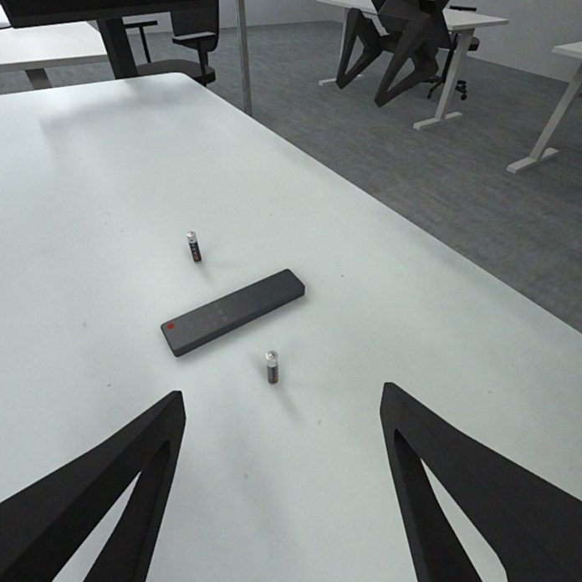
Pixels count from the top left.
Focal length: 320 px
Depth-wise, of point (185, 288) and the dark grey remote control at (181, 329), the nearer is the dark grey remote control at (181, 329).
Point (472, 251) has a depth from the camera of 167.9 cm.
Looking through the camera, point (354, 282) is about 38.4 cm away.
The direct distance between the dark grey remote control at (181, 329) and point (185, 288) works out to 7.0 cm.
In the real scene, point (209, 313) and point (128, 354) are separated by 8.4 cm, point to point.
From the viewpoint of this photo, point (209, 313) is 33.3 cm away.
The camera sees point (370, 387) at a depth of 29.4 cm.
